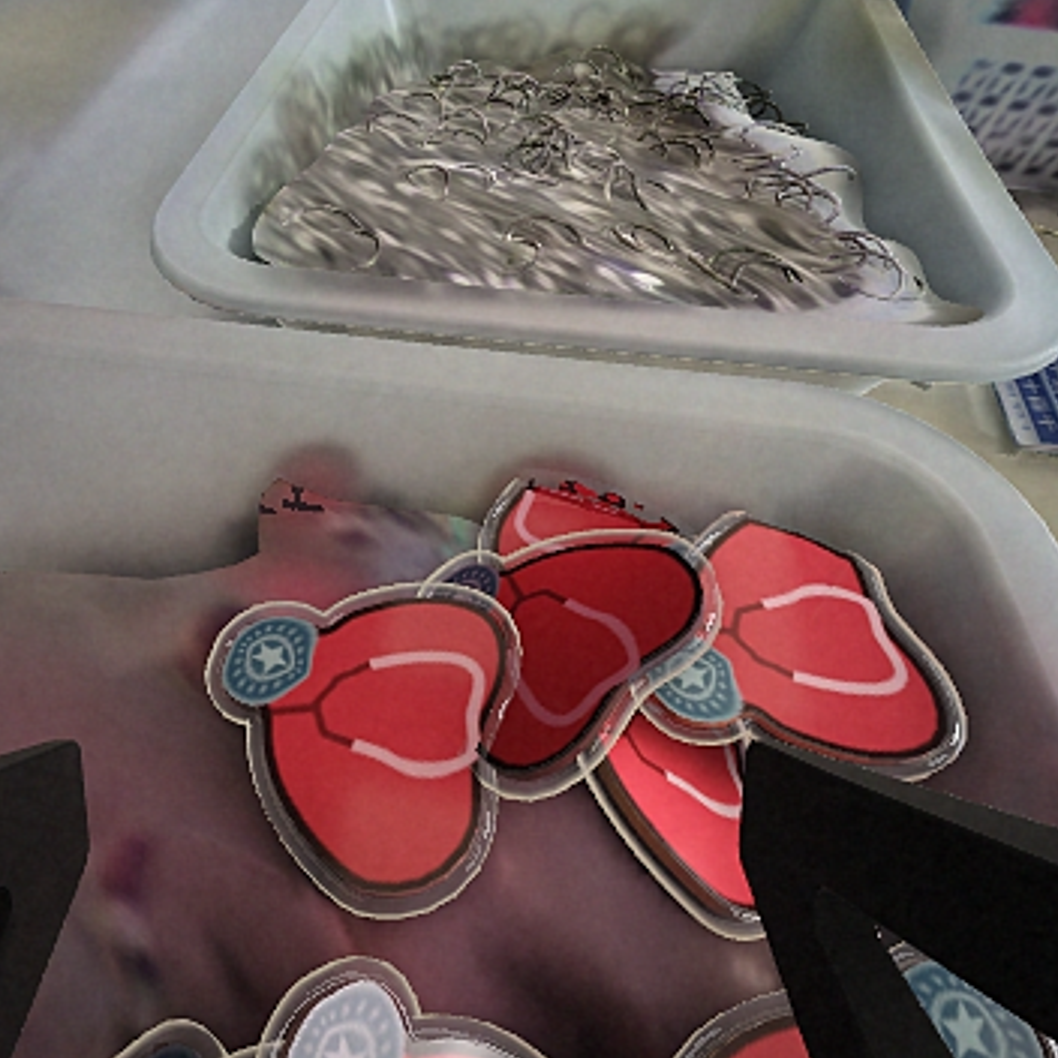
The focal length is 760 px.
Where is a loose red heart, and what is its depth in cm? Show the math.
Location: (383, 722)
Endpoints: (353, 595), (399, 919)
Apparent size = √((399 - 353)² + (919 - 595)²) = 327 px
True size ≈ 5.3 cm
Depth = focal length · true size / apparent size = 760 · 5.3 / 327 = 12.3 cm
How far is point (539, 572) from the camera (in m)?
0.151
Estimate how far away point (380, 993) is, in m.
0.101
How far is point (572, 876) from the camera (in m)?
0.121
